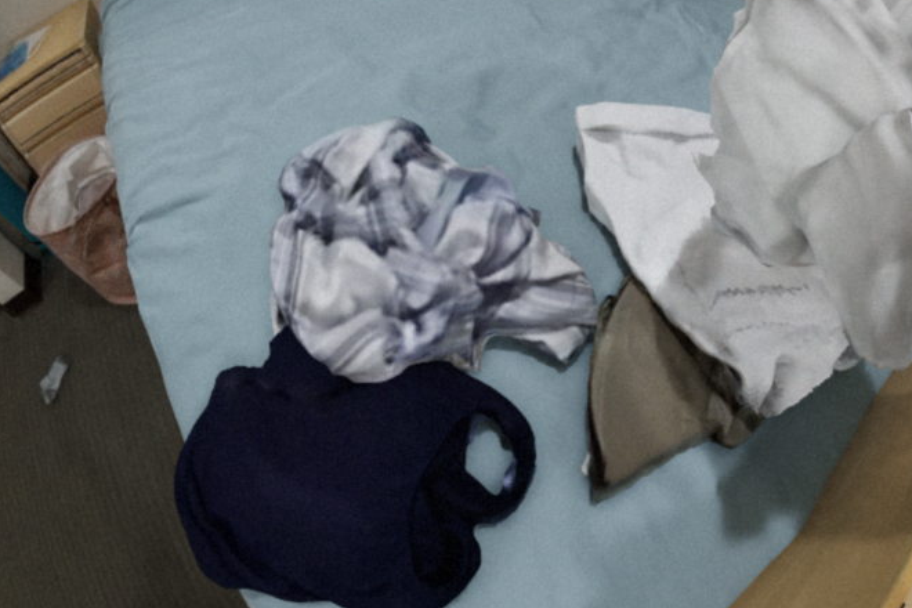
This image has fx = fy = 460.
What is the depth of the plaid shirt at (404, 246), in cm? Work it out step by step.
Physical span ≈ 21.7 cm
Edge pixels: (269, 261), (540, 233)
Span in the image = √((540 - 269)² + (261 - 233)²) = 272 px
Distance from the camera = focal length × physical span / span in the image = 460 × 21.7 / 272 = 36.7 cm
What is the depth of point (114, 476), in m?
1.096
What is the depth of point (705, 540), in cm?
27.4
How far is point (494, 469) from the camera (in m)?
0.340
